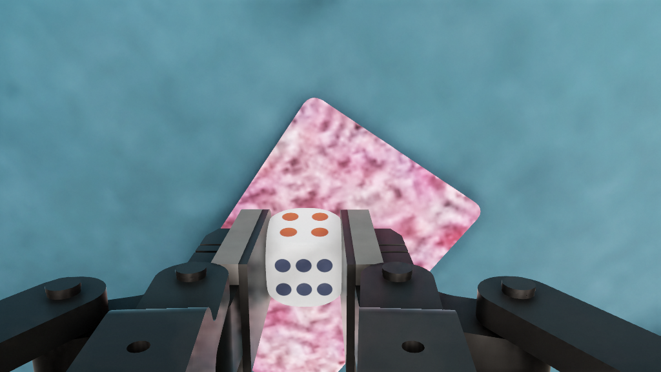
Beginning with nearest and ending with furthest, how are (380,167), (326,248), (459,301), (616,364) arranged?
(616,364), (459,301), (326,248), (380,167)

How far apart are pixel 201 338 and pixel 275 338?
105mm

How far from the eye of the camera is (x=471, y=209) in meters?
0.146

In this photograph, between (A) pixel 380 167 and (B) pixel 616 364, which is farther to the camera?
(A) pixel 380 167

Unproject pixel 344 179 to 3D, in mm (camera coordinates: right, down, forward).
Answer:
(4, -2, 143)

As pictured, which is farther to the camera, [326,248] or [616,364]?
[326,248]

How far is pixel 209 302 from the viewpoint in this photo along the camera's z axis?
8.1 cm

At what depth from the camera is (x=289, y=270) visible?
0.402 ft

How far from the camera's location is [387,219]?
14.8cm

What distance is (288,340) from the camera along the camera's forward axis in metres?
0.165

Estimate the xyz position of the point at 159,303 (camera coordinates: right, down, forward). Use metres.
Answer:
(-0.025, 0.017, 0.080)

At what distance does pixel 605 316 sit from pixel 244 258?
0.194ft

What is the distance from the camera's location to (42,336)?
7.5 centimetres

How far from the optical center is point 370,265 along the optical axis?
0.308ft

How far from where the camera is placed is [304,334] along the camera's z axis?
0.539 ft

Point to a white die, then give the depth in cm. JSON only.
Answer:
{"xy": [299, 233], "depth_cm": 12.4}

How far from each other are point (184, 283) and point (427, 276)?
0.128ft

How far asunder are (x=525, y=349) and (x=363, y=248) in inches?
1.46
